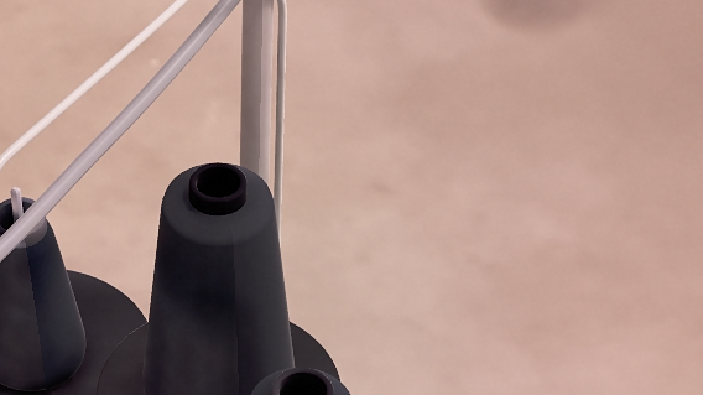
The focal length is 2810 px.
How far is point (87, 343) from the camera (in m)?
1.527
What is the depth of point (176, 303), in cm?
136.4
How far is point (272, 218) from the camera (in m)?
1.347
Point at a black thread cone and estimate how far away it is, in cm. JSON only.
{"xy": [213, 323], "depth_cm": 136.3}
